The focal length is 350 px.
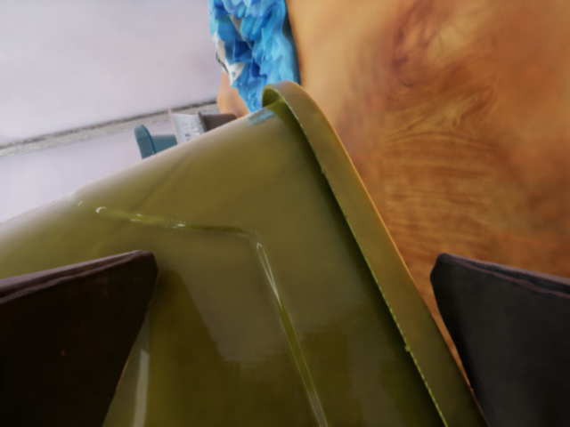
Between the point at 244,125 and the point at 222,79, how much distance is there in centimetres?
56.9

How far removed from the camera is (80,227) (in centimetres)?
12.7

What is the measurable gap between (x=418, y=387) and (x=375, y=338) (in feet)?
0.05

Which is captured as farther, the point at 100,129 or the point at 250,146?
the point at 100,129

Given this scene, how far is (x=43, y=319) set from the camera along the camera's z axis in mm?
60

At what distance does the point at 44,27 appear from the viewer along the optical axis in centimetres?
40.6

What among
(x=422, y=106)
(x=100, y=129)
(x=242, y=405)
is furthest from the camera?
(x=100, y=129)

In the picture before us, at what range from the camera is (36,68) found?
0.50 meters

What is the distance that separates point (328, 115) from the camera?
24.8 centimetres

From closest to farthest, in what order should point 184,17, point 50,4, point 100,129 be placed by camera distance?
point 50,4
point 184,17
point 100,129

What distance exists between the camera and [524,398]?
0.230ft

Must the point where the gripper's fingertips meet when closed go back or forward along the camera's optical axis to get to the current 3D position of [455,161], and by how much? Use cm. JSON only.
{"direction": "forward", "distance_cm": 3.8}

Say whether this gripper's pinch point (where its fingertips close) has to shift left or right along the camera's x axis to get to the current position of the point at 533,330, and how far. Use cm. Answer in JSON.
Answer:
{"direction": "right", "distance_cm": 4.4}

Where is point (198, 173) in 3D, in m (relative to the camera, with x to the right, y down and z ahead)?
(-0.032, -0.014, 0.129)

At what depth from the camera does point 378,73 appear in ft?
0.57

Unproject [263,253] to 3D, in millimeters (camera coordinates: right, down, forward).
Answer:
(-7, 13, 114)

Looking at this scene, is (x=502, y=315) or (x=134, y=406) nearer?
(x=502, y=315)

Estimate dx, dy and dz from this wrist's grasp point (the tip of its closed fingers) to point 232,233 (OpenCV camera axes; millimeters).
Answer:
(-20, -3, 14)

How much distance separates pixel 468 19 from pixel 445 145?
0.151 feet

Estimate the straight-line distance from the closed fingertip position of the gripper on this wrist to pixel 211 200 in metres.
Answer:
0.04

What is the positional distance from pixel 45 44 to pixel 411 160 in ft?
1.60

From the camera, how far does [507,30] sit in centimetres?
10.6

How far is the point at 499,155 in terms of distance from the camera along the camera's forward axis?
0.12 m

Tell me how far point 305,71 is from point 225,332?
0.21 metres

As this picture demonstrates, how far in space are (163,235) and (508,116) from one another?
120 mm

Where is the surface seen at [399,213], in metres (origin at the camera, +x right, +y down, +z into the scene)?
(0.063, 0.000, 0.195)
